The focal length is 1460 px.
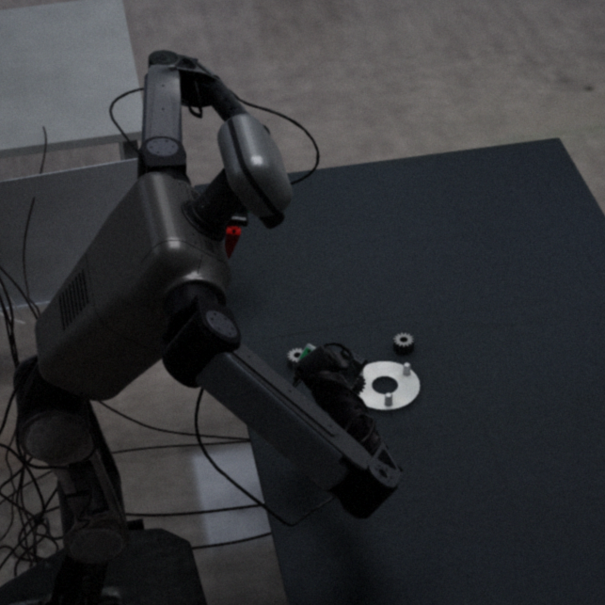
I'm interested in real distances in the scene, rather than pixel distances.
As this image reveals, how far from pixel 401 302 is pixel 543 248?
0.360m

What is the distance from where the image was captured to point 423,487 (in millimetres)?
2679

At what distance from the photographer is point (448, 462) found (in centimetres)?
272.6

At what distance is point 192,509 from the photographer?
12.608ft

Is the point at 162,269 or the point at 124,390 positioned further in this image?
the point at 124,390

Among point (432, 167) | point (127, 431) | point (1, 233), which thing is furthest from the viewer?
point (127, 431)

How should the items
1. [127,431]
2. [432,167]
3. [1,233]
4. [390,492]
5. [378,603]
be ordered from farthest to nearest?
[127,431]
[1,233]
[432,167]
[378,603]
[390,492]

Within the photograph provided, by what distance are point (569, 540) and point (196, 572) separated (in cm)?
102.0

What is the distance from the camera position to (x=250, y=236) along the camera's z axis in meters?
3.264

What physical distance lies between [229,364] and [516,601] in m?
0.656

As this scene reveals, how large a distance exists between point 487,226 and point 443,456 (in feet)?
2.348

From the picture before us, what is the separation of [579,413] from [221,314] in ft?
2.752

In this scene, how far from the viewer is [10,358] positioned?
4.311 metres

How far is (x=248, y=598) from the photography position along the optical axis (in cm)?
361.5

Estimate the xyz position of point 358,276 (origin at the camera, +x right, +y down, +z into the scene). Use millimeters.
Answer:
(122, -57, 3147)

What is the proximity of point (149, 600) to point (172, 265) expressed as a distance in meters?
1.121

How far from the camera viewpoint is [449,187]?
338.0cm

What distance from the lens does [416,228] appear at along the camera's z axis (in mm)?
3268

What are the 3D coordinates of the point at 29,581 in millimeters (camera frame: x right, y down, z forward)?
(-611, 623, 3268)

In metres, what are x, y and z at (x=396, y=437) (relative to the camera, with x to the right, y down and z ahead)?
(0.179, 0.257, 2.777)

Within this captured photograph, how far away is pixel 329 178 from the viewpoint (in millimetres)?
3423

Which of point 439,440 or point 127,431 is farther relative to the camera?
point 127,431

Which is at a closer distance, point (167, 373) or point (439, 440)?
point (439, 440)
